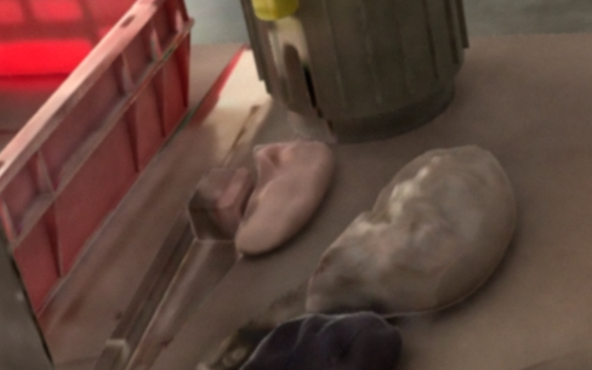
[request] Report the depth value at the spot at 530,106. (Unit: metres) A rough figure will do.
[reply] 1.10m
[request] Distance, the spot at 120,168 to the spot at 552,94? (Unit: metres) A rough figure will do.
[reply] 0.34m
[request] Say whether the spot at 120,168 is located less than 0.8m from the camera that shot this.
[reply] no
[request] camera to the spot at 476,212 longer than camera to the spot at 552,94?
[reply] no
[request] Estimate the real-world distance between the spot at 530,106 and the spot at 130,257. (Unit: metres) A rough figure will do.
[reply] 0.33m
